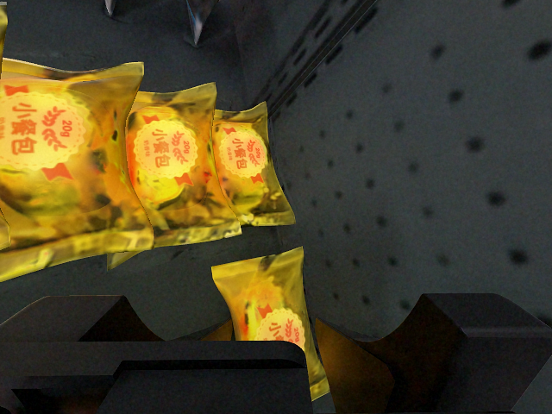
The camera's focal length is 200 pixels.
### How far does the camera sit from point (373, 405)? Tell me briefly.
The photo places point (373, 405) at a depth of 66 mm.

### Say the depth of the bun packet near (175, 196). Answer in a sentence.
The distance from the camera to the bun packet near (175, 196) is 126 mm.

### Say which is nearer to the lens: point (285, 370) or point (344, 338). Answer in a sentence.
For point (285, 370) versus point (344, 338), closer to the camera is point (285, 370).

